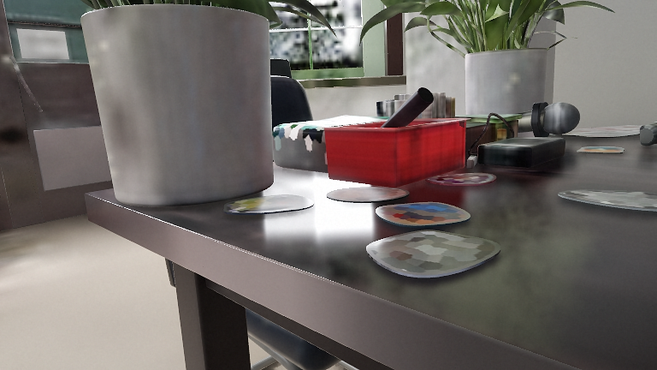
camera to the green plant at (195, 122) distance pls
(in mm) 346
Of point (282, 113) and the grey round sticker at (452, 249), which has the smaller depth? grey round sticker at (452, 249)
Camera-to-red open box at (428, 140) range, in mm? 417
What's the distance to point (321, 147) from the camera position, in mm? 467
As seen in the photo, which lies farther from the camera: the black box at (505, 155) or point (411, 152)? black box at (505, 155)
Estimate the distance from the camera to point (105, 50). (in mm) 338
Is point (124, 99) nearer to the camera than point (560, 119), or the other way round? point (124, 99)
